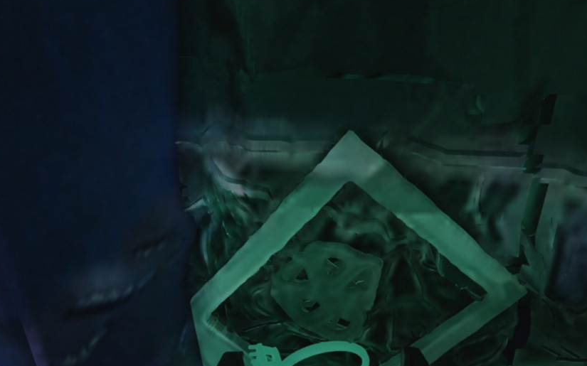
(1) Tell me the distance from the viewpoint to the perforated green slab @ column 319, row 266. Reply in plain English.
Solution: The perforated green slab @ column 319, row 266 sits about 103 millimeters away.
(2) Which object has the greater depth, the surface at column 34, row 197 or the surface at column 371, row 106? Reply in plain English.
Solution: Looks like the surface at column 371, row 106.
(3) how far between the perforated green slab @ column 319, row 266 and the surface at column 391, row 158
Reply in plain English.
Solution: Approximately 26 millimeters.
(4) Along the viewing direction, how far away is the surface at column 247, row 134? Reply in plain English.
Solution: About 98 millimeters from the camera.
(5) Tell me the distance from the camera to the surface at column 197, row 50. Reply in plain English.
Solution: Approximately 99 millimeters.
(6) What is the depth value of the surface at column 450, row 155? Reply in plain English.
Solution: The surface at column 450, row 155 sits about 91 millimeters away.
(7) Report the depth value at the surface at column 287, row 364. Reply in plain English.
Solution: It's about 110 millimeters away.
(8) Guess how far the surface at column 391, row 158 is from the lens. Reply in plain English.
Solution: It's 95 millimeters away.
